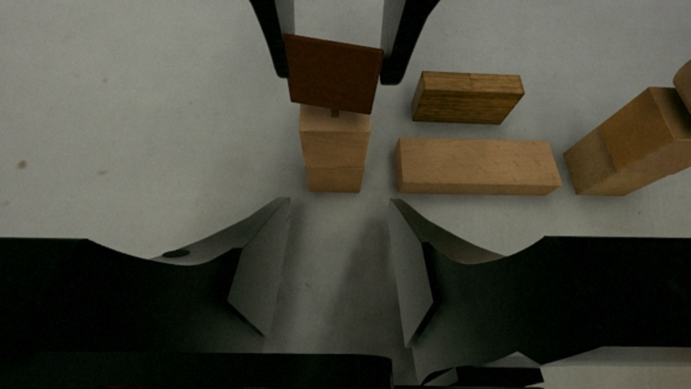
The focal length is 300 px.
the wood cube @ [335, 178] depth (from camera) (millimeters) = 161
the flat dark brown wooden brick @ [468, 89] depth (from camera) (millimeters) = 176
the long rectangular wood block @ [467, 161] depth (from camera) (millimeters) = 172
